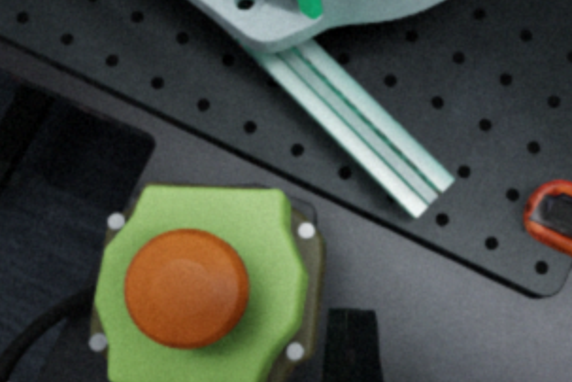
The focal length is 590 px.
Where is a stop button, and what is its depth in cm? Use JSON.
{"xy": [223, 271], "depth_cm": 19.6}
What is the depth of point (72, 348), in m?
0.277
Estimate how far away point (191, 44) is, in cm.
28.9
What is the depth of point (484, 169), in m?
0.279
